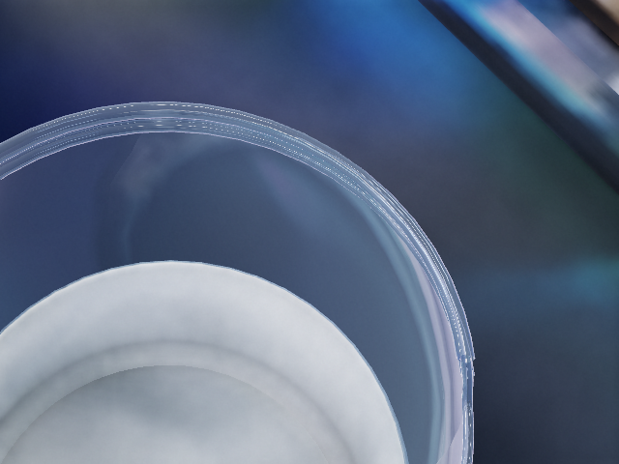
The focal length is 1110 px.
The scene depth at the surface at [555, 462] is 18.1 in.
Looking through the camera, the surface at [503, 309] is about 19.4 in away.
The camera's distance to the surface at [385, 83] comes out to 21.5 in.
From the viewpoint of this photo, the surface at [593, 262] is 20.2 in away.
Checking the surface at [289, 378] against the surface at [211, 96], the one with less depth is the surface at [289, 378].
From the lens, the surface at [594, 446] is about 18.4 in away.
